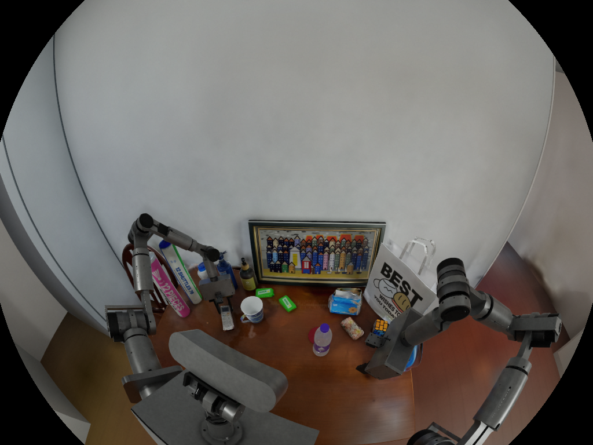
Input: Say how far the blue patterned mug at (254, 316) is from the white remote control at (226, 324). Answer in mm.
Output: 143
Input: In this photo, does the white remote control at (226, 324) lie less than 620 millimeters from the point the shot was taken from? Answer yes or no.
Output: no
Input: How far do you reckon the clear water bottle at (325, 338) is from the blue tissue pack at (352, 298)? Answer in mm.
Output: 290
